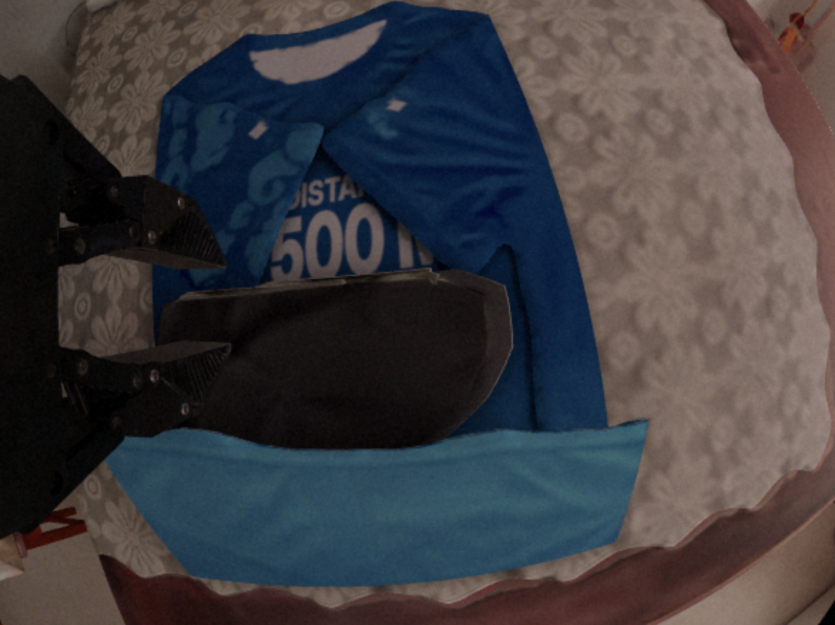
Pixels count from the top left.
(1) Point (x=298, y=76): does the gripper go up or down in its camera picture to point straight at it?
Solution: Up
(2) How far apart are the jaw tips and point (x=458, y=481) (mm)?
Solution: 171 mm
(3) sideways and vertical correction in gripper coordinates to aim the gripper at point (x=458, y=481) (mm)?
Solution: 129 mm right, 104 mm down
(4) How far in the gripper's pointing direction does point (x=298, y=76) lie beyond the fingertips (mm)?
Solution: 170 mm
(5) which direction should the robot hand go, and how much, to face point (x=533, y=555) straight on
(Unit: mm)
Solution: 197 mm right, 193 mm down
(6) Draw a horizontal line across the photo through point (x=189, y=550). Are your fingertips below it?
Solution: No
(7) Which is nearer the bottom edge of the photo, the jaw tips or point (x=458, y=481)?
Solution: Point (x=458, y=481)
